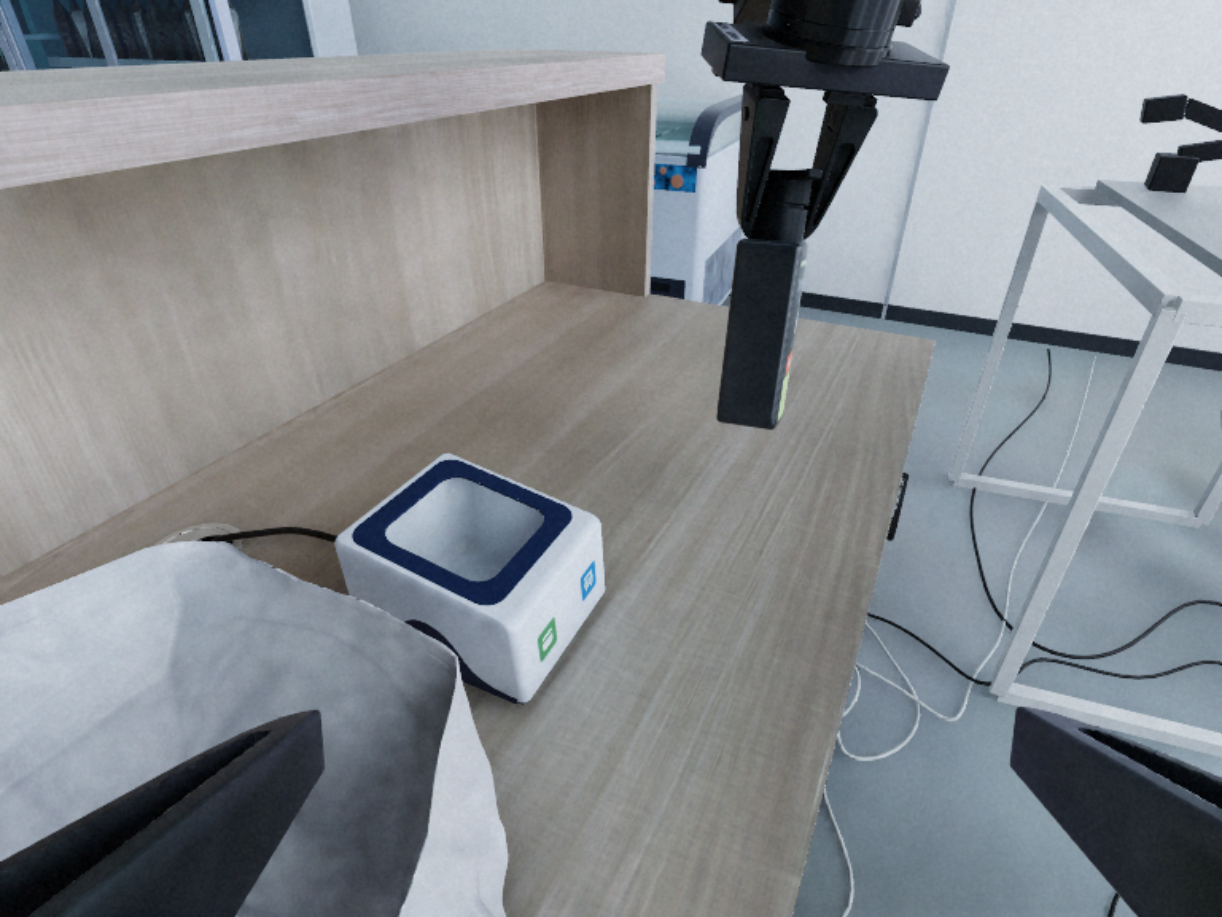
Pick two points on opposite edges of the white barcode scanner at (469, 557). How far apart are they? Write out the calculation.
Physical span ≈ 12.6 cm
Opposite edges: (385, 499), (576, 631)
Span in pixels = √((576 - 385)² + (631 - 499)²) = 232 px
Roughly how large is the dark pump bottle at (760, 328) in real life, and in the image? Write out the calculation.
Physical span ≈ 10.0 cm
Opposite edges: (746, 426), (773, 240)
Span in pixels = √((773 - 746)² + (426 - 240)²) = 188 px
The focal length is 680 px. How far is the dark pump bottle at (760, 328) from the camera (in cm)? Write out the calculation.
Distance = focal length × physical span / span in pixels = 680 × 10.0 / 188 = 36.2 cm
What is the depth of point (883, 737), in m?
1.170
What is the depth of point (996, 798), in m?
1.079
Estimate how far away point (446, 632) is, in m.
0.339
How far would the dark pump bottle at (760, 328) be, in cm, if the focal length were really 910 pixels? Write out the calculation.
Distance = focal length × physical span / span in pixels = 910 × 10.0 / 188 = 48.4 cm
